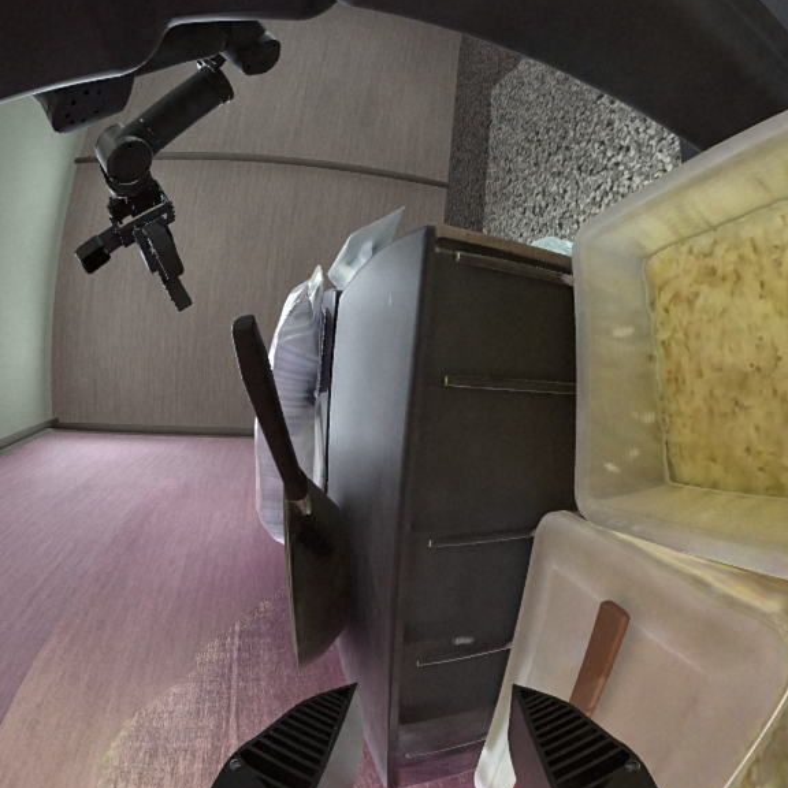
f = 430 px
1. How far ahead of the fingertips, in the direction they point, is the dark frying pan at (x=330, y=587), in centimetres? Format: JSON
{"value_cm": 25.8}
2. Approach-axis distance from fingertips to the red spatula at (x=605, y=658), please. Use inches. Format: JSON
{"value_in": 2.8}
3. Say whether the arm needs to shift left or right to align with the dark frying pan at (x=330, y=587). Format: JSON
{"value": "left"}
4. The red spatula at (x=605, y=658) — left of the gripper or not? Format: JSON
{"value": false}
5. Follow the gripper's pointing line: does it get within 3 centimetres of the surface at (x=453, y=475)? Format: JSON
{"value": false}
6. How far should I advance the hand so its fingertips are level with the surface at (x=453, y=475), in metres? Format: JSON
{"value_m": 0.148}
